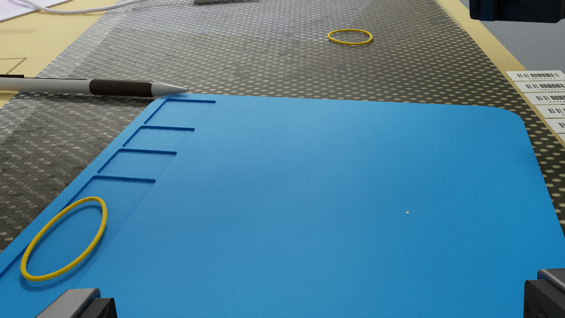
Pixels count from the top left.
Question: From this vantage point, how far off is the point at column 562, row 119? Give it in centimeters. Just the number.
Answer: 32.8

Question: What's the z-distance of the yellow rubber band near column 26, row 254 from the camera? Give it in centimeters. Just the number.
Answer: 22.6

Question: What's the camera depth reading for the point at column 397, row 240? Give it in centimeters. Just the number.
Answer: 22.8

